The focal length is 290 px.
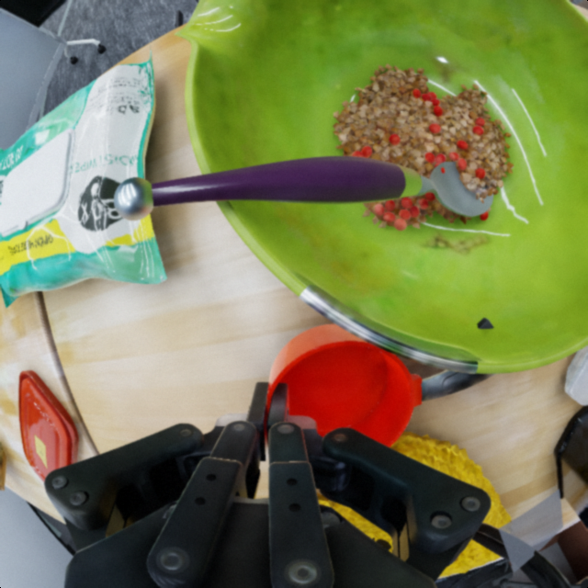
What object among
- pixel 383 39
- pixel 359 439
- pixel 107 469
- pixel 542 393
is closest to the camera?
pixel 107 469

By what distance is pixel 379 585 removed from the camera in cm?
3.4

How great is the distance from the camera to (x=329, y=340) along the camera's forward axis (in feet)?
0.401

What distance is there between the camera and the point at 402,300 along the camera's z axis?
0.107 metres

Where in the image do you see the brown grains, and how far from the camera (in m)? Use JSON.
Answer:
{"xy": [478, 146], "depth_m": 0.118}

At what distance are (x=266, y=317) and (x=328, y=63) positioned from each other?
150 mm

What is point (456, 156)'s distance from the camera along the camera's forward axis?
11.8cm

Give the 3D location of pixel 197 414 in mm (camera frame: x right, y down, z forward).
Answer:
(-70, 88, 187)

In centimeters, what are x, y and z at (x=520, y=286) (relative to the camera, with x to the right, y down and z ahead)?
(10.2, -0.4, 10.1)

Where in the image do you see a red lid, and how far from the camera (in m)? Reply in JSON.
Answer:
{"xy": [61, 438], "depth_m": 0.216}

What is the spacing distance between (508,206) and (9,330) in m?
0.497

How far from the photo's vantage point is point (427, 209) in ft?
0.438

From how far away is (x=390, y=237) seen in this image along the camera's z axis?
0.134m

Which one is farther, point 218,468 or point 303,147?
point 303,147

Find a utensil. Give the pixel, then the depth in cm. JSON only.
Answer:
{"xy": [260, 186], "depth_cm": 6.5}

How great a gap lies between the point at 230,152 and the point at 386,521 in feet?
0.437

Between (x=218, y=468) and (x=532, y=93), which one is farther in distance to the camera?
(x=532, y=93)

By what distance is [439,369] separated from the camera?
0.153 m

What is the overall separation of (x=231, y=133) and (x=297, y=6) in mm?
80

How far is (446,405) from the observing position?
15.5 cm
